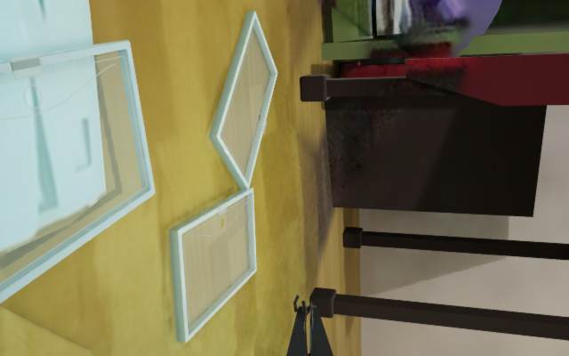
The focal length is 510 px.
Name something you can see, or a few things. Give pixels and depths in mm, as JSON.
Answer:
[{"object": "clear framed panel", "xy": [204, 279], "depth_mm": 635}]

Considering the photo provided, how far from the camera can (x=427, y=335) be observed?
6.224 feet

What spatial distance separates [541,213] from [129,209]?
1564 mm

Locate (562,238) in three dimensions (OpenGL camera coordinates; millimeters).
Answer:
(901, -195, -1659)

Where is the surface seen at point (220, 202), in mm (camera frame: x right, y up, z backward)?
(-86, -33, -691)

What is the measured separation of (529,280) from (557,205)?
280 mm

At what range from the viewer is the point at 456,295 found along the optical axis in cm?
182.0

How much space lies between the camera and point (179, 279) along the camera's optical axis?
1.895 ft

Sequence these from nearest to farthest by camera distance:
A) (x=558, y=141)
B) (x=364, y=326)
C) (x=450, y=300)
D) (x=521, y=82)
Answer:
(x=521, y=82)
(x=558, y=141)
(x=450, y=300)
(x=364, y=326)

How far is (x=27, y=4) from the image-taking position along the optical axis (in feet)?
1.092

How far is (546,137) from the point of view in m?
1.591

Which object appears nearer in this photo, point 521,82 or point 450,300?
point 521,82

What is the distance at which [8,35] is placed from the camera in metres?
0.320

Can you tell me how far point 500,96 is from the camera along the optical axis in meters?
0.938

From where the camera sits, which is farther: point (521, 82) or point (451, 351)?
point (451, 351)

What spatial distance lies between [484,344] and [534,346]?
0.162 metres

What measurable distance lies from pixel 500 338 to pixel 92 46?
1827 mm

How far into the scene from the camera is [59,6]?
1.182 feet
